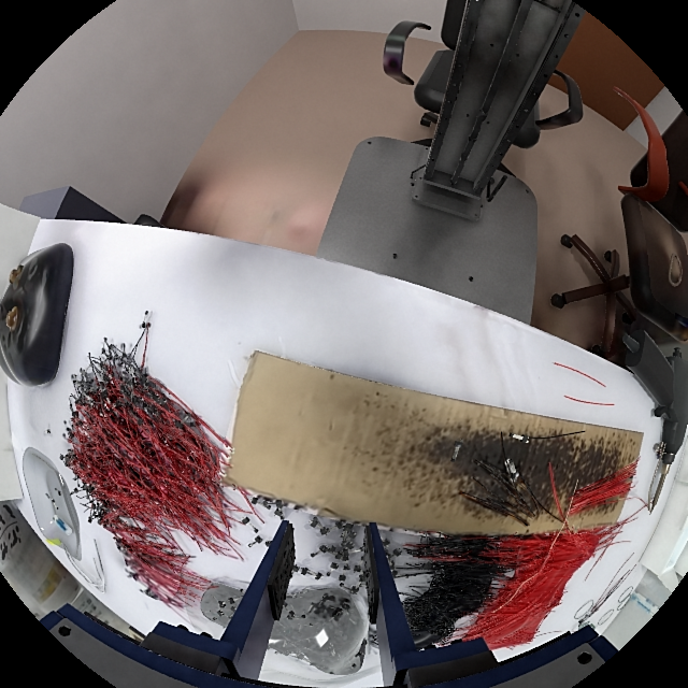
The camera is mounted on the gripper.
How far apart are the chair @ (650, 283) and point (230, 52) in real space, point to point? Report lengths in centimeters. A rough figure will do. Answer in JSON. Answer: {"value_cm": 208}
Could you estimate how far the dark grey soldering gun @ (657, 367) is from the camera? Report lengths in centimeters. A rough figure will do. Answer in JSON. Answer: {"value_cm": 16}
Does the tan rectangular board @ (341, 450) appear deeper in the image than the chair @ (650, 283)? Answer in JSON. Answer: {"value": false}
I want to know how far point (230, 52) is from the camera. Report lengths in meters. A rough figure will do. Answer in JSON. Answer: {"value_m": 0.86}
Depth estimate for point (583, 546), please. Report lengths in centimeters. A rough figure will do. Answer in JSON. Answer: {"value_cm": 16}
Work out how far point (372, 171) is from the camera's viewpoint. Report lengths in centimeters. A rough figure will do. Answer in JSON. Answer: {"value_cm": 62}
